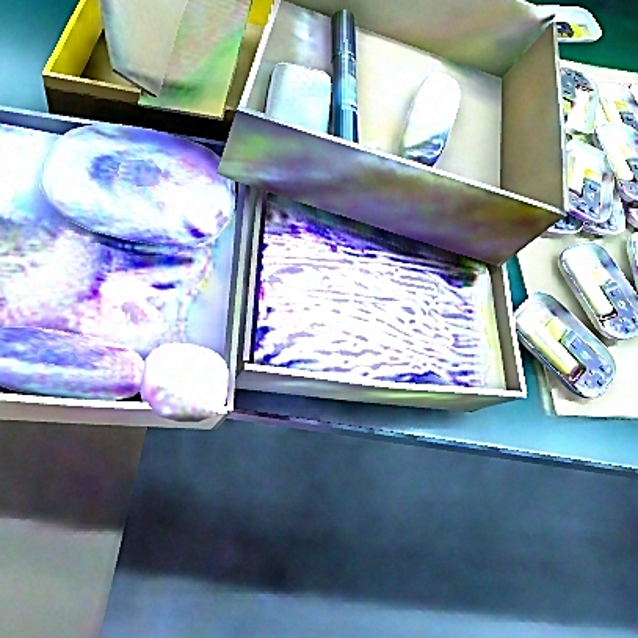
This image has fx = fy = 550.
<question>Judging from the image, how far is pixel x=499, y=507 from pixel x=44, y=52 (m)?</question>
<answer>1.181 m</answer>
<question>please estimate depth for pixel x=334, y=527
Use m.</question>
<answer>1.106 m</answer>
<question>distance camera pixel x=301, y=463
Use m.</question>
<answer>1.126 m</answer>
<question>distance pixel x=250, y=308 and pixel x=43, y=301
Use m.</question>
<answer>0.124 m</answer>
